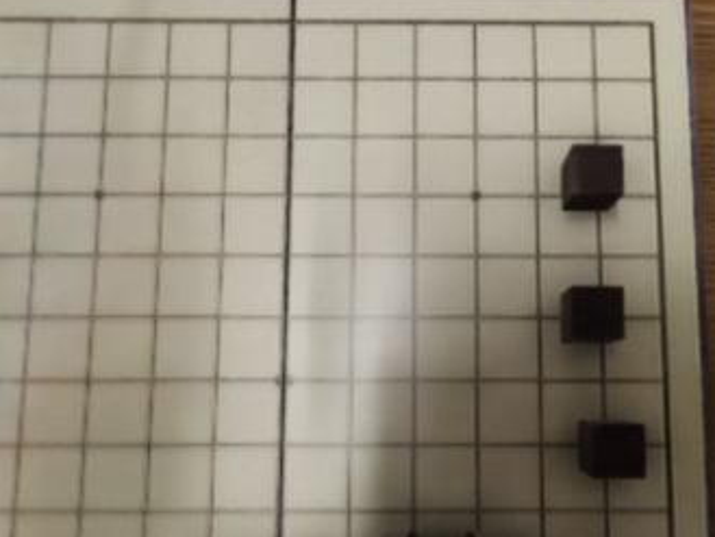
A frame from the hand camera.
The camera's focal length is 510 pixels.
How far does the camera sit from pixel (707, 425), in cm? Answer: approximately 9.6cm
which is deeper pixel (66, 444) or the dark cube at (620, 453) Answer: pixel (66, 444)
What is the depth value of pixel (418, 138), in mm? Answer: approximately 122mm
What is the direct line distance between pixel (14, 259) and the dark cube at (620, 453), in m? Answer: approximately 0.138m
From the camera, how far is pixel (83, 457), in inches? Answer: approximately 4.7in
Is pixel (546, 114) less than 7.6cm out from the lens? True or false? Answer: false
